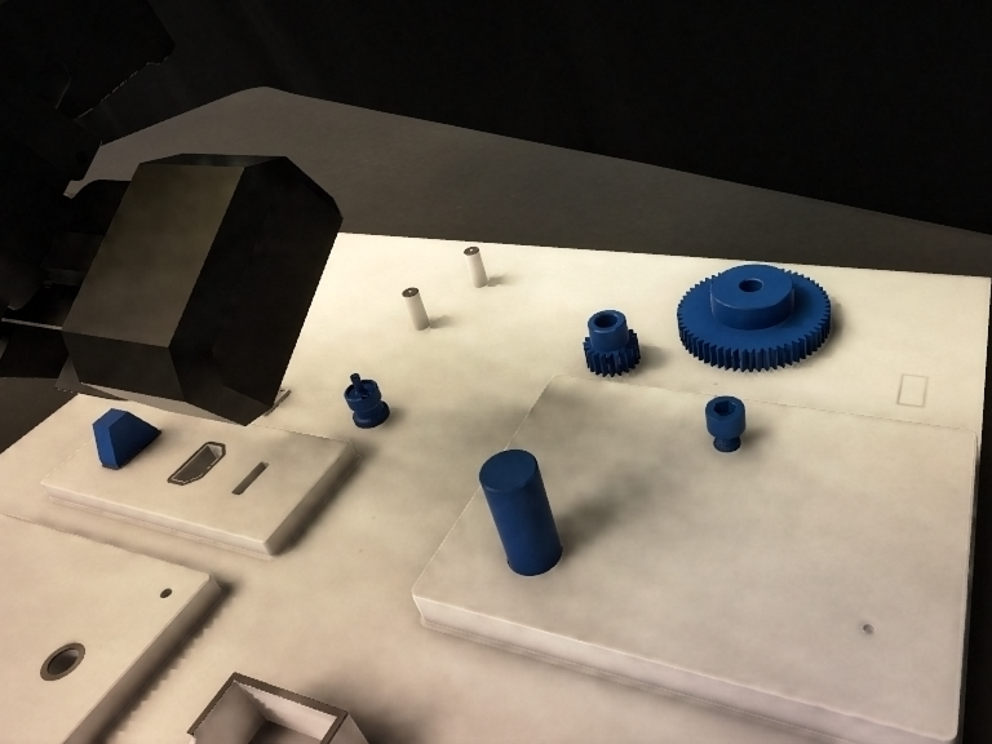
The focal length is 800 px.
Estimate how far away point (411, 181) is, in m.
0.528
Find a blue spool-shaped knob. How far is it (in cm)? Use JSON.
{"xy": [372, 416], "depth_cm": 32.0}
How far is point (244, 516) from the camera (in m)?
0.279
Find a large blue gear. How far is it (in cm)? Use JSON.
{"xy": [751, 330], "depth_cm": 31.8}
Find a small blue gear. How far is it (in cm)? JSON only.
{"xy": [619, 351], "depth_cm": 31.9}
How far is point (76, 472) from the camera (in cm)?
31.3
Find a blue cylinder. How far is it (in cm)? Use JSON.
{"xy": [518, 517], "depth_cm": 21.9}
